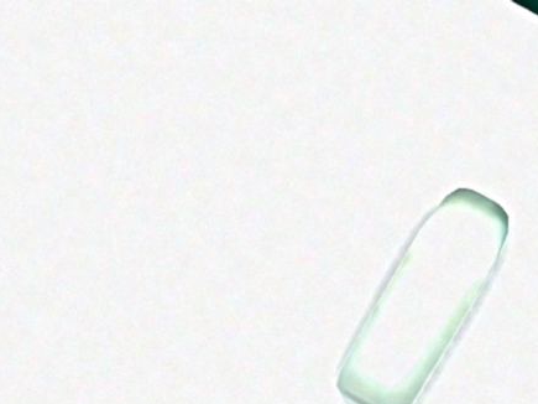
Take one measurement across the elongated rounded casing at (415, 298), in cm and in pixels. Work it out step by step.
True span ~ 3.4 cm
Edge pixels: (389, 283), (461, 325)
Span in the image = sqrt((461 - 389)**2 + (325 - 283)**2) = 83 px
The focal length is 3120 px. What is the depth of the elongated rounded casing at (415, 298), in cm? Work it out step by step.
Depth = focal length * true span / span in the image = 3120 * 3.4 / 83 = 127.8 cm
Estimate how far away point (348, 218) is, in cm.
132.1
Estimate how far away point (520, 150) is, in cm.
132.1
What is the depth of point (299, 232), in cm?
132.1
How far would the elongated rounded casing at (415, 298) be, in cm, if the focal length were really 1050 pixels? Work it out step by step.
Depth = focal length * true span / span in the image = 1050 * 3.4 / 83 = 43.0 cm
